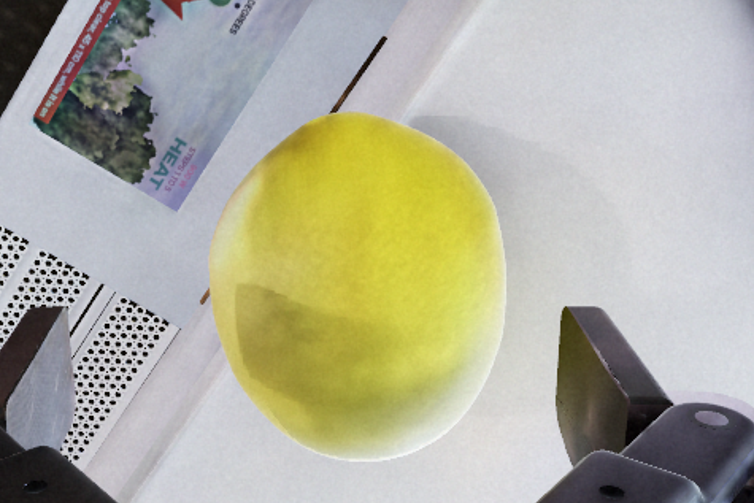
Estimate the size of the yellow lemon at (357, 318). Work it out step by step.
Actual span ≈ 7.6 cm
Opposite edges: (357, 111), (357, 461)
Span in pixels = 461 - 111 = 350 px
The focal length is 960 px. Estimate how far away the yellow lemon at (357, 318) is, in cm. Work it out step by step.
Distance from the camera = focal length × actual span / span in pixels = 960 × 7.6 / 350 = 20.8 cm
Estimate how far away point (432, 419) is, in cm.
20.5
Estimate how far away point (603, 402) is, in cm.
13.9
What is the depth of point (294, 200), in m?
0.196
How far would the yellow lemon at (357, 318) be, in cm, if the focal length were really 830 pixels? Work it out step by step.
Distance from the camera = focal length × actual span / span in pixels = 830 × 7.6 / 350 = 18.0 cm
